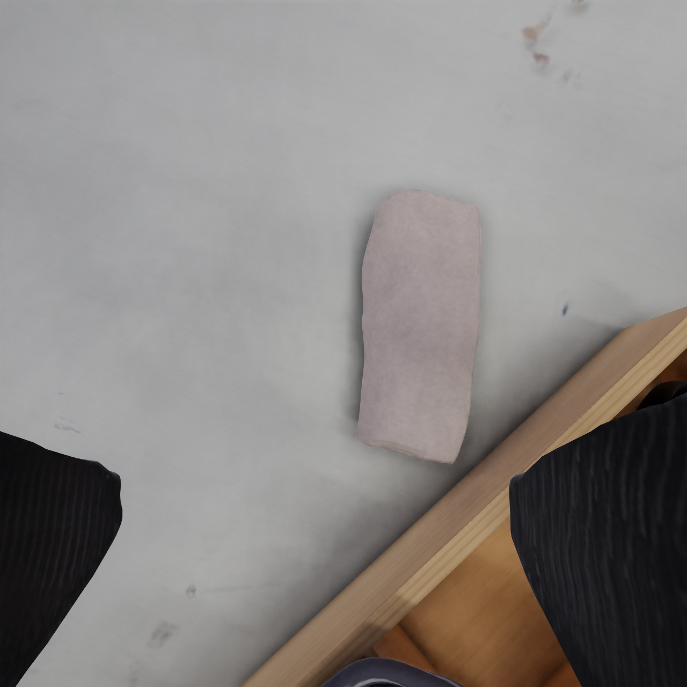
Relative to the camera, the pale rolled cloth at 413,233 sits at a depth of 0.179 metres.
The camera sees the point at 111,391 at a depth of 0.210 metres.
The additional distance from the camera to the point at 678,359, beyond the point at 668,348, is 0.023 metres.
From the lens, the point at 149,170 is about 0.221 metres away.
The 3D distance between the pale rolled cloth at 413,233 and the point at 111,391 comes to 0.149 metres.
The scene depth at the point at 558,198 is 0.209 metres.
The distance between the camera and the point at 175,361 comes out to 0.210 metres.
